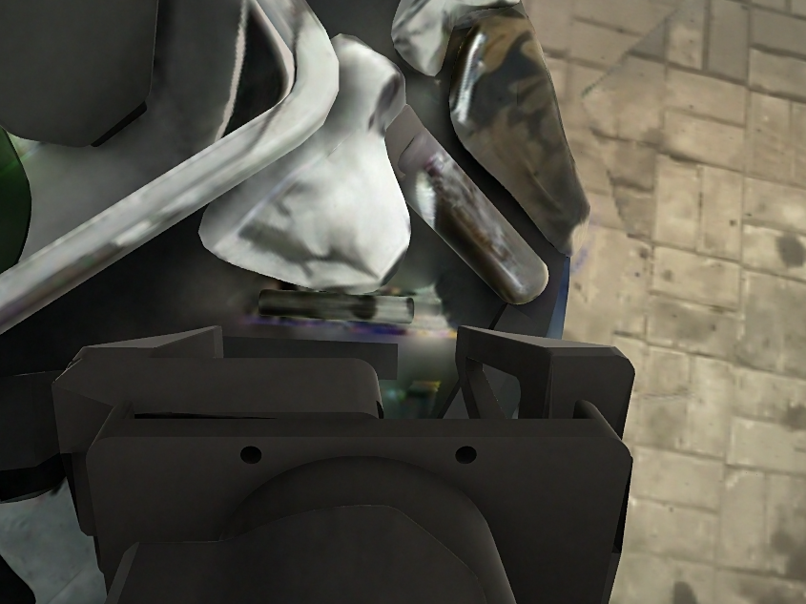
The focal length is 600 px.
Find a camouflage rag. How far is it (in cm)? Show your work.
Position in the image: (526, 115)
Endpoints: (476, 22), (544, 236)
Size in the image = sqrt((544 - 476)**2 + (236 - 22)**2) = 225 px
Actual size ~ 11.8 cm
Distance = focal length * actual size / size in the image = 600 * 11.8 / 225 = 31.5 cm
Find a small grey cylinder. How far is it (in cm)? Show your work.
Position in the image: (352, 303)
Endpoints: (258, 301), (413, 310)
Size in the image = sqrt((413 - 258)**2 + (310 - 301)**2) = 155 px
Actual size ~ 6.6 cm
Distance = focal length * actual size / size in the image = 600 * 6.6 / 155 = 25.5 cm
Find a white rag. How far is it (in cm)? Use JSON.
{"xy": [446, 8], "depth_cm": 29.1}
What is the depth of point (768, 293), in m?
1.279
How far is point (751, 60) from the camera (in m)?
1.350
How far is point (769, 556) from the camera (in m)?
1.196
